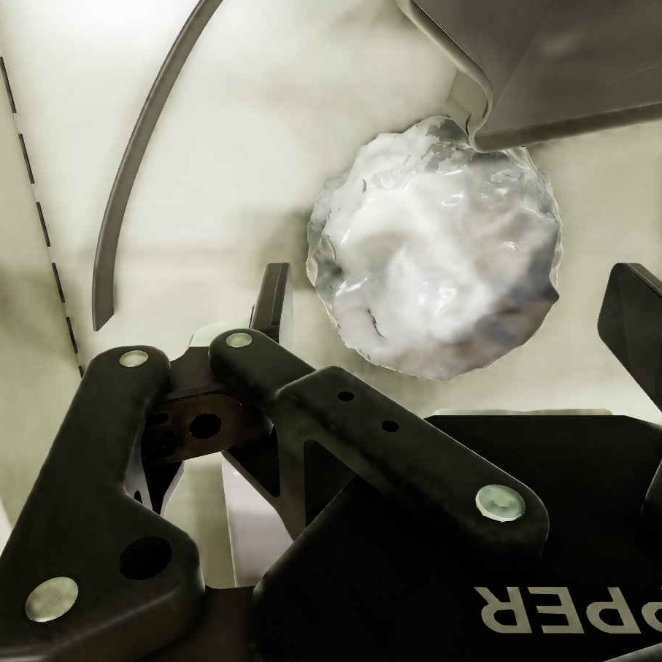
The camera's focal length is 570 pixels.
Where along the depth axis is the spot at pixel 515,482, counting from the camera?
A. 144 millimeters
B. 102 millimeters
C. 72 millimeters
C
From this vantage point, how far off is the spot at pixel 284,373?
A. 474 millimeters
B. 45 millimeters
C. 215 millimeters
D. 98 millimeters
D
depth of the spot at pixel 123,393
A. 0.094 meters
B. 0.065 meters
A
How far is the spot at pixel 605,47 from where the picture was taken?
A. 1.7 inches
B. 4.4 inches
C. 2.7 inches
B
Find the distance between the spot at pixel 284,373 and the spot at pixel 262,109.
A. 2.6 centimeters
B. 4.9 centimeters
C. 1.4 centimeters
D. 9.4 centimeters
D
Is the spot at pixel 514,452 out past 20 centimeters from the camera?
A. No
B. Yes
A
